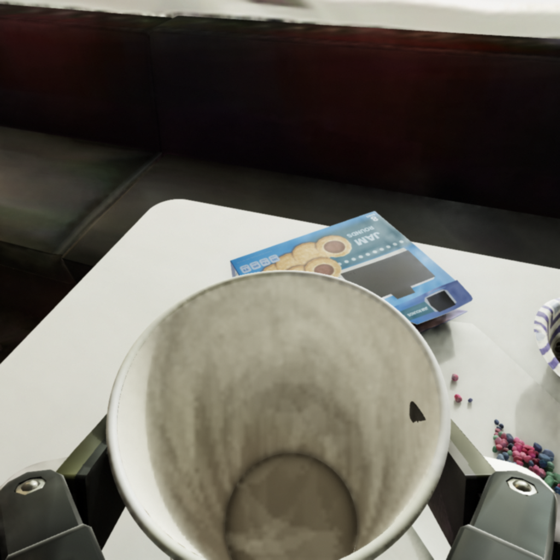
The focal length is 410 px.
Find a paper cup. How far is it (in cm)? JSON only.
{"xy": [271, 359], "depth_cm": 16.4}
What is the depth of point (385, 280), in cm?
42.9
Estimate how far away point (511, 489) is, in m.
0.078
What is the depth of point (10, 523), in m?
0.070
